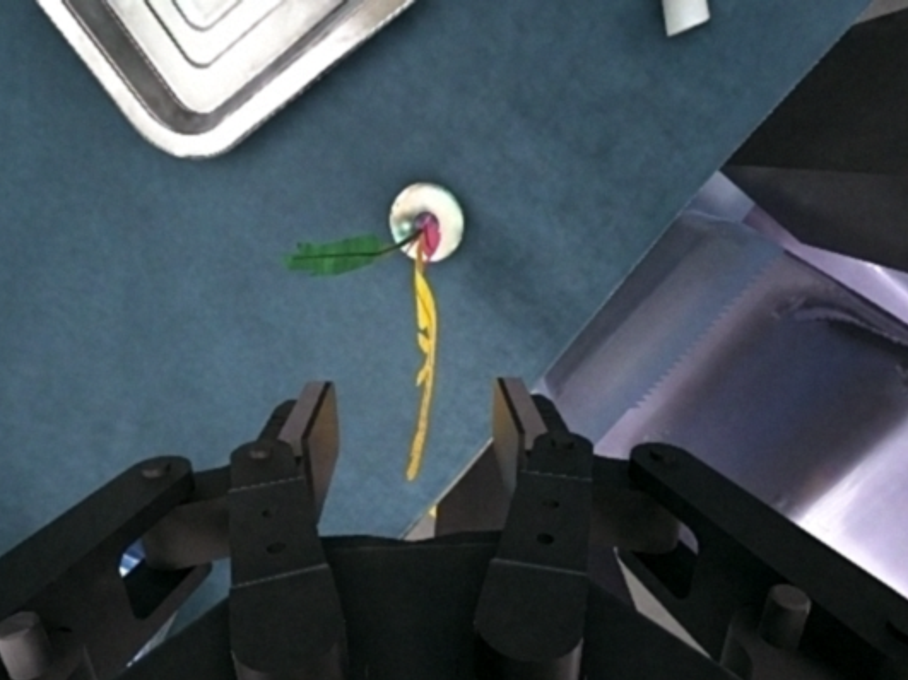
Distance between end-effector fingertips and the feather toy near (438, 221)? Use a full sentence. The distance separating the feather toy near (438, 221) from the fingertips is 17.6 centimetres.
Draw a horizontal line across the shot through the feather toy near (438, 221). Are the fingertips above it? No.
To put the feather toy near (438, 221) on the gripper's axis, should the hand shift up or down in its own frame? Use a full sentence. In the gripper's frame, the vertical direction toward the feather toy near (438, 221) is up.
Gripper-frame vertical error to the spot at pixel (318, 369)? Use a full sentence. For the arm to point straight at the spot at pixel (318, 369), its up/down shift in the tool frame is 5.8 centimetres down.
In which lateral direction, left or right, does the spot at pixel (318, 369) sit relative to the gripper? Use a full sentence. The lateral correction needed for the spot at pixel (318, 369) is to the left.
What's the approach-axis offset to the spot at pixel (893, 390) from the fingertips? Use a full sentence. In the gripper's forward direction, the gap from the tips to the spot at pixel (893, 390) measures 16.6 centimetres.
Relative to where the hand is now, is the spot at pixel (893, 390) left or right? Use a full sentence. To grasp the spot at pixel (893, 390), the jaws have to slide right.
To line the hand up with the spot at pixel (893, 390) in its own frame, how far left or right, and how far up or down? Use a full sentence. To center the spot at pixel (893, 390) on the tool axis, the gripper moves 28.5 centimetres to the right and 6.5 centimetres down.
